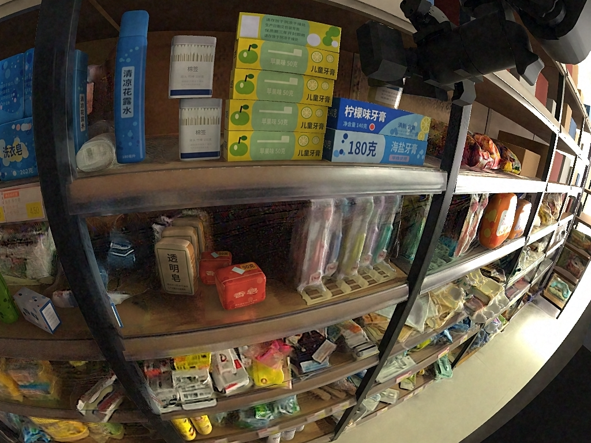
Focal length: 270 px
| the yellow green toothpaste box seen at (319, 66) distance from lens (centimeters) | 32.6 |
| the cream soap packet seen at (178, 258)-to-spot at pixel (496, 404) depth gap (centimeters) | 65.9 |
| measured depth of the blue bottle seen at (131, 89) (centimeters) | 26.8 |
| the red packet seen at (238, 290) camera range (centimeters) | 45.4 |
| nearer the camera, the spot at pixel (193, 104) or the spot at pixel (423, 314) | spot at pixel (193, 104) |
